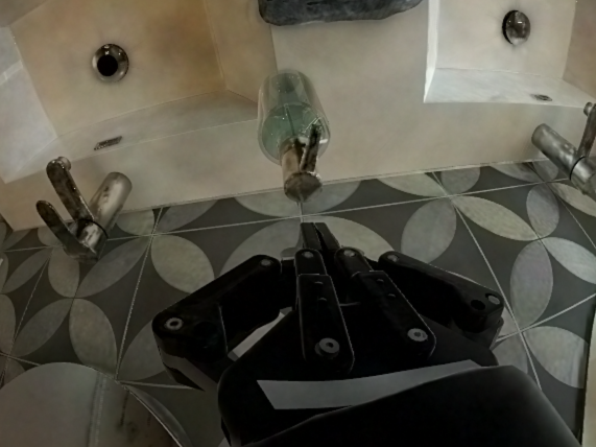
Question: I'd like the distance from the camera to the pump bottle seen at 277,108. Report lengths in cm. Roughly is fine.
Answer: That's 24 cm.

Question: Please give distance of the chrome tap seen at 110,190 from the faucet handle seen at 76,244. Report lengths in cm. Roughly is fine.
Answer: Roughly 11 cm in a straight line.

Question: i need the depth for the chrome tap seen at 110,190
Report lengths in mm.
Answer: About 363 mm.

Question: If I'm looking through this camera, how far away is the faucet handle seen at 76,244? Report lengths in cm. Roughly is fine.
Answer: I'd estimate 29 cm.

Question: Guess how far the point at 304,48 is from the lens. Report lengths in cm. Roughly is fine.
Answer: 30 cm.

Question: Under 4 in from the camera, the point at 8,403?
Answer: no

